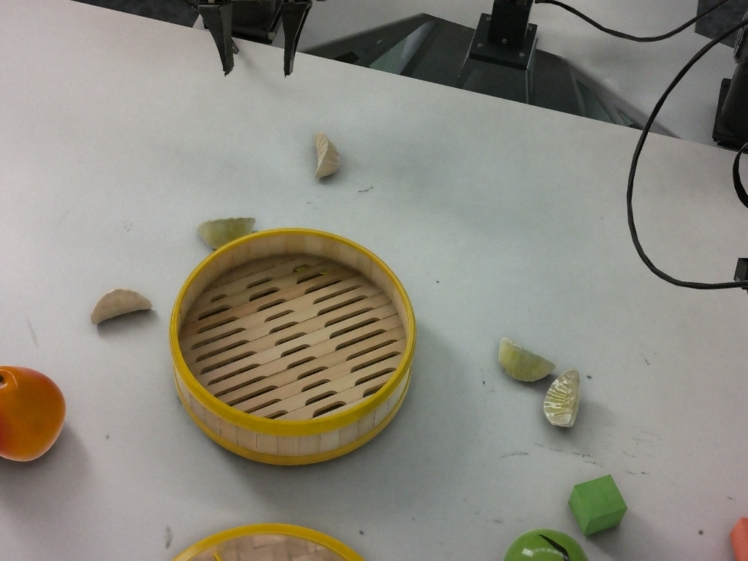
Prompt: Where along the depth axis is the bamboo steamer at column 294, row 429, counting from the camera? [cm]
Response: 98.3 centimeters

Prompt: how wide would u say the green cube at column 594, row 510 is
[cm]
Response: 4.6 centimeters

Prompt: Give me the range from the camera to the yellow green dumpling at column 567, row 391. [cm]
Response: 106.8 centimeters

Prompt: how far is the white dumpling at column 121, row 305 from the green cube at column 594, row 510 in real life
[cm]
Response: 47.4 centimeters

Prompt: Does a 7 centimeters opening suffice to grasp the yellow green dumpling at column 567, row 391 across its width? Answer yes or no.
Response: Yes

